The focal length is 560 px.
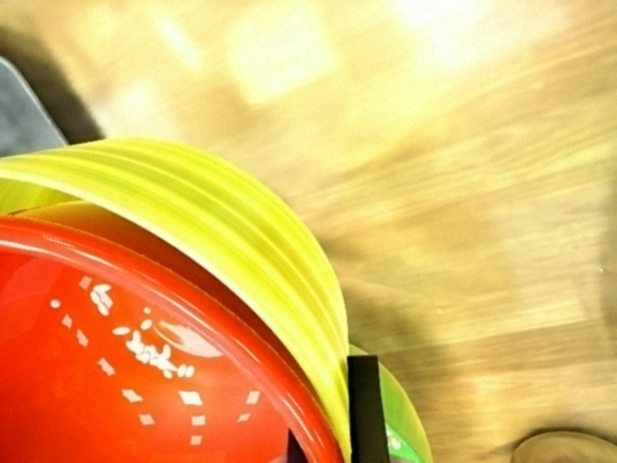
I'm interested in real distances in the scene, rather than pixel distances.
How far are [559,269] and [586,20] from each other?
0.113 metres

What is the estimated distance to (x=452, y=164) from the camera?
10.20 inches

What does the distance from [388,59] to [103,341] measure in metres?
0.163

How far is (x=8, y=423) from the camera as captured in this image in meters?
0.152

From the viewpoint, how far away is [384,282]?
1.004 feet

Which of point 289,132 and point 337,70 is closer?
point 337,70

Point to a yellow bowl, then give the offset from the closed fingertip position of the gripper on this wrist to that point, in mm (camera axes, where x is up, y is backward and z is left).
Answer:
(260, 252), offset (33, 26, 14)

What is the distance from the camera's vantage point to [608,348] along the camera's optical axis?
0.281 metres

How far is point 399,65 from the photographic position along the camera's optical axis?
0.244 metres

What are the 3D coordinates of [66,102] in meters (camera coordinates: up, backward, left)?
(0.072, -0.316, 0.136)

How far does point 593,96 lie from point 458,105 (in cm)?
5.3

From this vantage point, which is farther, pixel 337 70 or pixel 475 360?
pixel 475 360

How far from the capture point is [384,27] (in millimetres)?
238

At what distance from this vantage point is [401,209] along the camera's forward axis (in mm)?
280

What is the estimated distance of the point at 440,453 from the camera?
36.0 centimetres

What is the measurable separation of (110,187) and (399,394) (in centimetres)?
23.7

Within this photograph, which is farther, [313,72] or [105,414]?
[313,72]

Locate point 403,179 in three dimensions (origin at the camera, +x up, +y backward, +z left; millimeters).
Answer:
(25, -271, -46)
